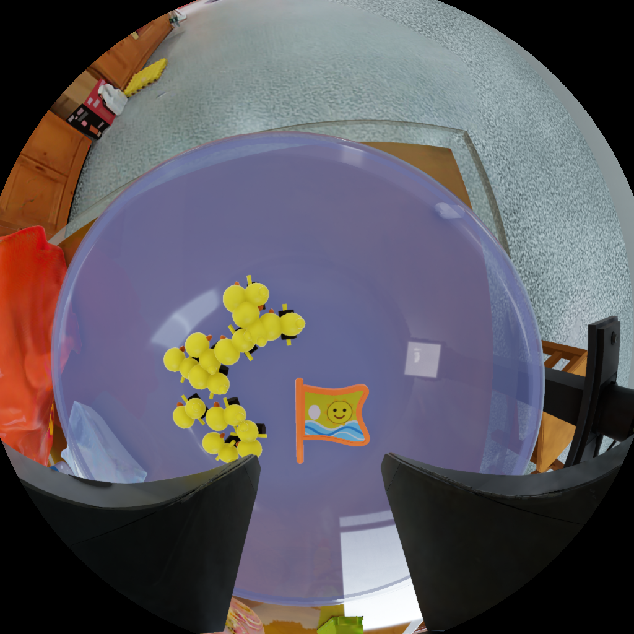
Point (308, 402) and point (441, 482): which of them is farther from the lens? -> Point (308, 402).
Say whether the orange toy flag @ (332, 405) is located less than 30 cm from the camera that shot this. -> Yes.
depth of the small yellow duckling @ (241, 314) -> 11.5 cm.
does point (197, 343) sit closer to the lens than point (558, 407) does -> Yes.
Camera-wise, point (257, 473) or point (58, 286), which is closer? -> Point (257, 473).
